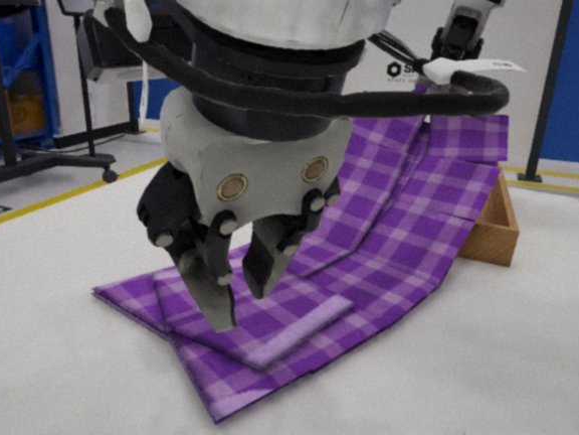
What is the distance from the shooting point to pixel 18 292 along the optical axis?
0.370 metres

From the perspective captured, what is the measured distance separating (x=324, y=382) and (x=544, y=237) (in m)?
0.398

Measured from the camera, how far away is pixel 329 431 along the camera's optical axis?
0.271 m

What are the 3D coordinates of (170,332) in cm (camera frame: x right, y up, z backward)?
(-8.1, -7.8, -32.7)

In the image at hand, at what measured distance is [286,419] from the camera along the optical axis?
27.6 cm

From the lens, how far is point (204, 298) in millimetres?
216

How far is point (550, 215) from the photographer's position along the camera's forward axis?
660 millimetres

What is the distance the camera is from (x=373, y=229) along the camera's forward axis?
1.604 feet

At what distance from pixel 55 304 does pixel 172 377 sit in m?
0.125

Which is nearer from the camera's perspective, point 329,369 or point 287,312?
point 329,369

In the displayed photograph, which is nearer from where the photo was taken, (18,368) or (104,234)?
(18,368)

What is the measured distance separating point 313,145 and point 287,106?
83mm

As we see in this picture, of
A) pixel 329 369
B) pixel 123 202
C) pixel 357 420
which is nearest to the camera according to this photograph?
pixel 357 420

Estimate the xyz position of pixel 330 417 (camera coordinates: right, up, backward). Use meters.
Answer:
(0.023, -0.115, -0.281)

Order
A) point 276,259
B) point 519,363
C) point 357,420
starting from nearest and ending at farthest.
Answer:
point 276,259 < point 357,420 < point 519,363

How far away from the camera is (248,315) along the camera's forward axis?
34.7cm

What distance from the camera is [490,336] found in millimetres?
376

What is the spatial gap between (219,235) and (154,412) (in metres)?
0.136

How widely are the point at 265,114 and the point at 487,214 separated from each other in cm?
53.2

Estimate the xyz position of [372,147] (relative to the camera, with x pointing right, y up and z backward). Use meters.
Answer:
(0.096, 0.081, -0.571)

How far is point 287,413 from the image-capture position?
0.281 m

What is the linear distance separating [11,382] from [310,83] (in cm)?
25.2

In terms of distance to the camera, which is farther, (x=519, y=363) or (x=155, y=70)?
(x=519, y=363)
